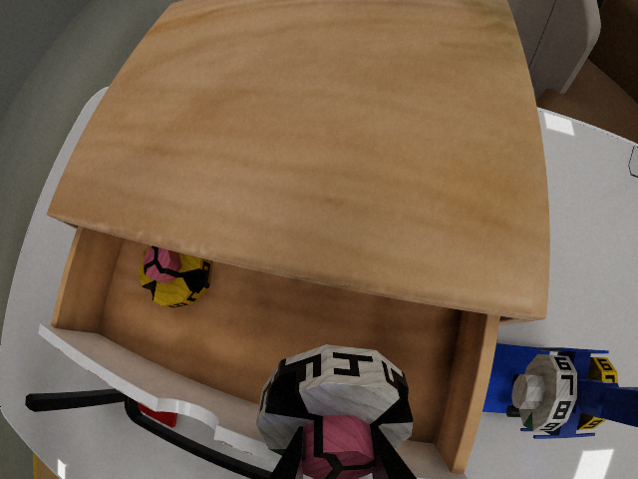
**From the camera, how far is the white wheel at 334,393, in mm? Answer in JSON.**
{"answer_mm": 98}

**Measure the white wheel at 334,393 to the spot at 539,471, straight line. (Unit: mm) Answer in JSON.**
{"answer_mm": 364}

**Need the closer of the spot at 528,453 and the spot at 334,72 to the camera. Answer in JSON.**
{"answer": "spot at 334,72"}

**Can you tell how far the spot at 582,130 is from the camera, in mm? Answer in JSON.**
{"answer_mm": 352}

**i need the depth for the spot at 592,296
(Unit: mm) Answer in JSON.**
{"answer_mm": 287}

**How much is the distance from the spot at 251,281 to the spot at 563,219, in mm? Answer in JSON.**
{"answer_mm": 380}

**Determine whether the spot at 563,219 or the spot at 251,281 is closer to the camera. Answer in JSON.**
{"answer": "spot at 251,281"}

